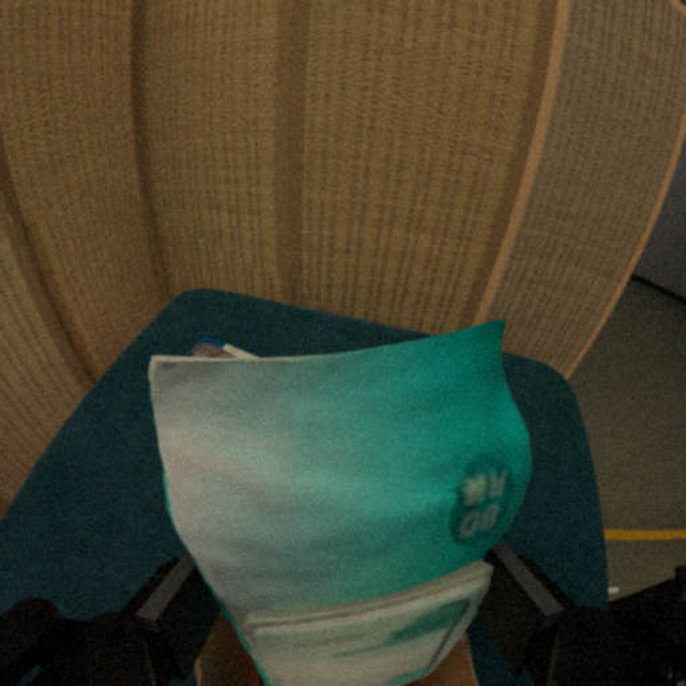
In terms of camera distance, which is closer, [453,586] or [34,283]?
[453,586]

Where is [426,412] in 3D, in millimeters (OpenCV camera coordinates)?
(19, 16, 74)

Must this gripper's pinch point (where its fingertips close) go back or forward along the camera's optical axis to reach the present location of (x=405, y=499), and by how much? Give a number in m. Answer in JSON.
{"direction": "back", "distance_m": 0.019}

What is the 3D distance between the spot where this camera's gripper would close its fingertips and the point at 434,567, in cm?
2.9

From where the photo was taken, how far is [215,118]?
2.118ft

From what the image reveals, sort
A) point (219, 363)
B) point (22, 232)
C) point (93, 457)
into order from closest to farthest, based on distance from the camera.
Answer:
point (219, 363)
point (93, 457)
point (22, 232)

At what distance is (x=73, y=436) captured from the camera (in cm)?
31.4

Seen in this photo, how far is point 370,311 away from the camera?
0.978 metres

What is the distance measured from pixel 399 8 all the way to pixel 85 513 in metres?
0.976

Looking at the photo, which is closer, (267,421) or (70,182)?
(267,421)

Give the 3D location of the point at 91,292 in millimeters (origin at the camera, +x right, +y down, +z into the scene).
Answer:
(-599, -120, 635)

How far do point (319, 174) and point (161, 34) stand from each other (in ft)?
1.999

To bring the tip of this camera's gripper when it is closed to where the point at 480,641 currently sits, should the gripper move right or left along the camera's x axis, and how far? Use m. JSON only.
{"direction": "right", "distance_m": 0.124}

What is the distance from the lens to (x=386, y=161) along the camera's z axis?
685 millimetres

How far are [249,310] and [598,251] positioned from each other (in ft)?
3.109

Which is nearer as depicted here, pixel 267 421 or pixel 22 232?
pixel 267 421

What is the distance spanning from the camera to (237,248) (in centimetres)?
88.8

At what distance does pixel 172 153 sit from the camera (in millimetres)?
730

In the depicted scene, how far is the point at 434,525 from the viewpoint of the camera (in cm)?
6.4

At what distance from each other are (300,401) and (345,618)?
0.053 m

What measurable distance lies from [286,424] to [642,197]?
1.104 m

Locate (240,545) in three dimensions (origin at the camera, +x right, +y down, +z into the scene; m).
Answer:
(-0.020, 0.039, 0.054)

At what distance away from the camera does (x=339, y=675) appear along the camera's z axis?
7.2cm

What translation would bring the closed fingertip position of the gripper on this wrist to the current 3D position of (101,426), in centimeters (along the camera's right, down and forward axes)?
(-30.5, 3.6, 25.2)

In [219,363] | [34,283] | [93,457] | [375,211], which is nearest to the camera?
[219,363]

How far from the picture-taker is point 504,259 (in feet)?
2.691

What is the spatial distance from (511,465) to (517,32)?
861 millimetres
